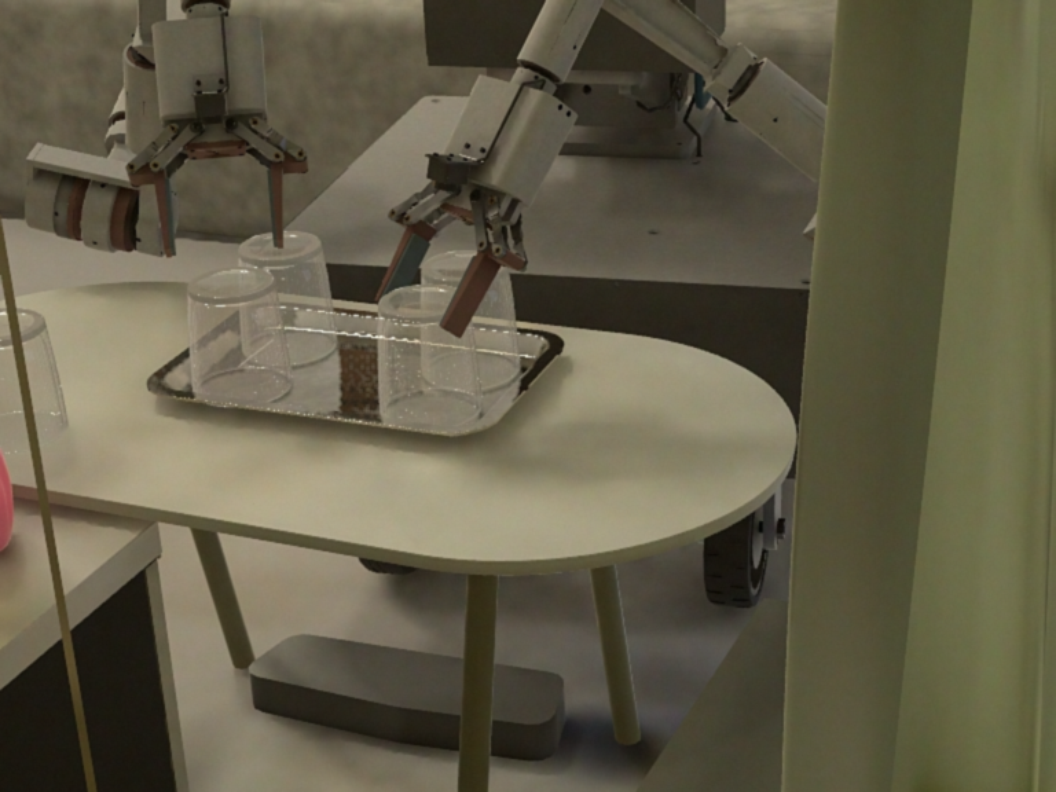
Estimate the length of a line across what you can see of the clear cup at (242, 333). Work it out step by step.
Actual size ≈ 7.6 cm
Opposite edges: (188, 337), (284, 331)
Size in pixels = √((284 - 188)² + (337 - 331)²) = 96 px
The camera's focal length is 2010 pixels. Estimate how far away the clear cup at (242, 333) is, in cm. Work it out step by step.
Depth = focal length × actual size / size in pixels = 2010 × 7.6 / 96 = 159.1 cm
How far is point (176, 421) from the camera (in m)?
1.588
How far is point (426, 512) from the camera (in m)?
1.430
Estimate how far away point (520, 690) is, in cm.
187.0
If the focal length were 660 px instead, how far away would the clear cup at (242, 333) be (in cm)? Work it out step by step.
Depth = focal length × actual size / size in pixels = 660 × 7.6 / 96 = 52.2 cm
